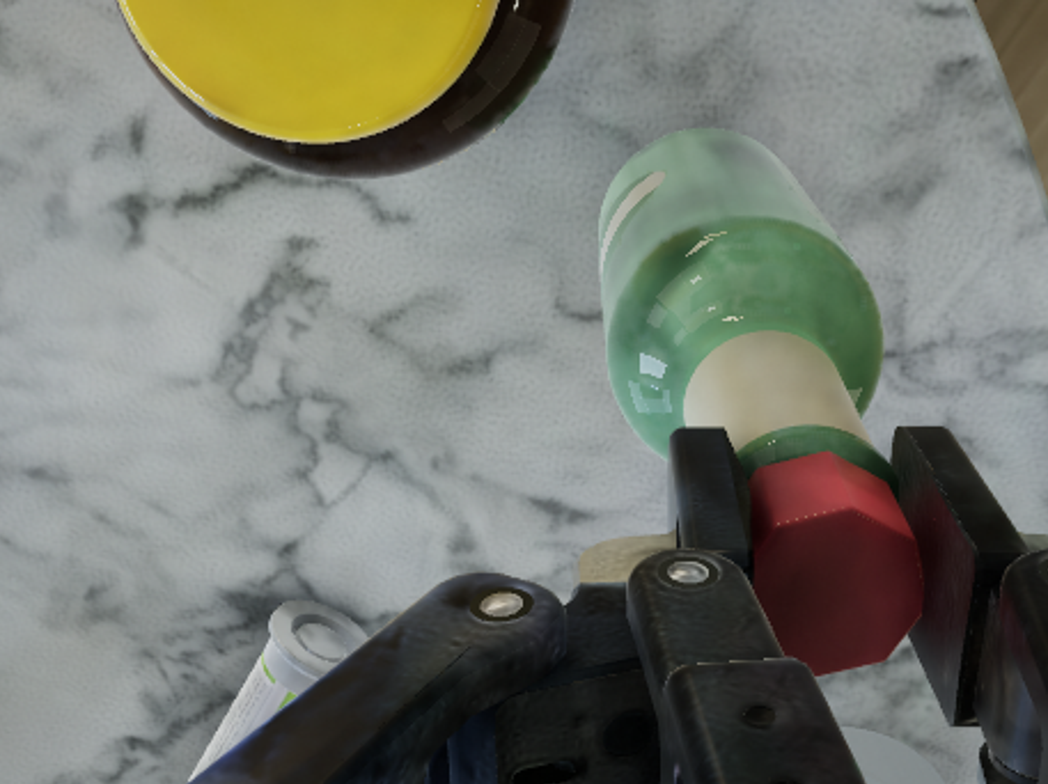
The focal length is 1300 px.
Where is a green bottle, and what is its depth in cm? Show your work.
Pixel: (778, 319)
Edges: (605, 334), (877, 308)
Size in the image = √((877 - 605)² + (334 - 308)²) = 273 px
Real size ≈ 4.6 cm
Distance from the camera = focal length · real size / size in the image = 1300 · 4.6 / 273 = 21.9 cm
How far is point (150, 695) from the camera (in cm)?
40.8
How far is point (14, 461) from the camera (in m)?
0.379
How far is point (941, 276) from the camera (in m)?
0.357
